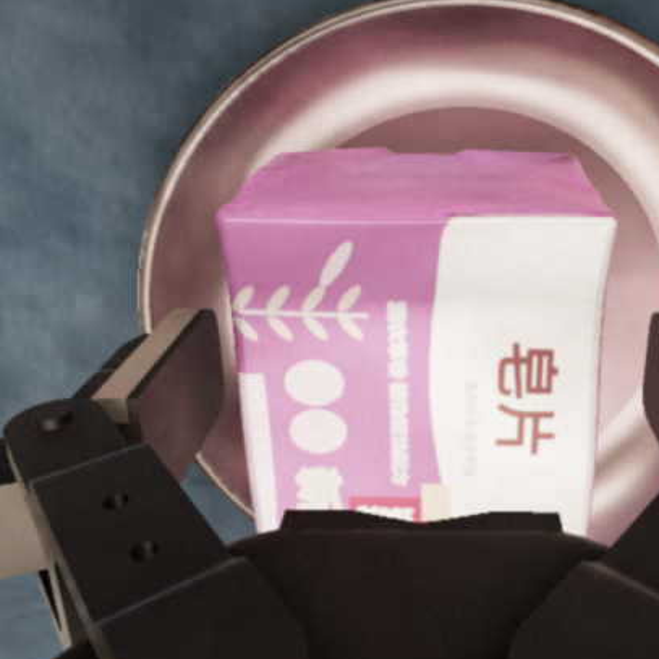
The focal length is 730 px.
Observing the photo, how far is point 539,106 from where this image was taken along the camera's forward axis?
0.145m

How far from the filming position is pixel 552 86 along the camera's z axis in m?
0.142

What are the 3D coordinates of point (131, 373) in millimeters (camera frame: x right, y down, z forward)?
(-29, 6, 118)

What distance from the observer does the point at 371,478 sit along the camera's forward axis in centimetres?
13.8

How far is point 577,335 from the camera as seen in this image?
119 mm

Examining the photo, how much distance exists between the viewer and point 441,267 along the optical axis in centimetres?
11.8

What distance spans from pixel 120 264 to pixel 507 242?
98 mm

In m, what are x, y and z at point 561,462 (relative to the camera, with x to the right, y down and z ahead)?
(0.042, 0.024, 0.129)

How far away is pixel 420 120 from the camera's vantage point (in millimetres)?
150

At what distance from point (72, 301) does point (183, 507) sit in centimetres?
11.8

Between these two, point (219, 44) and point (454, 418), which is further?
point (219, 44)

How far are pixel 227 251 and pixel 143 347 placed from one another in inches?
0.84

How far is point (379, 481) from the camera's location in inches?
5.43

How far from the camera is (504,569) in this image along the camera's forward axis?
7.3 centimetres

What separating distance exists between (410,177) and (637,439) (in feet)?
0.297

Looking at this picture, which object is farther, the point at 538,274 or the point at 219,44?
the point at 219,44

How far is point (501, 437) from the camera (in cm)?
12.9

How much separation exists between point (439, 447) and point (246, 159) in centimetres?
7.2

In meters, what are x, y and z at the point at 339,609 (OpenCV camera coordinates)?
(0.001, 0.026, 0.070)

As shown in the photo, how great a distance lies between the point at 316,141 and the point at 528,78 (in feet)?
0.152
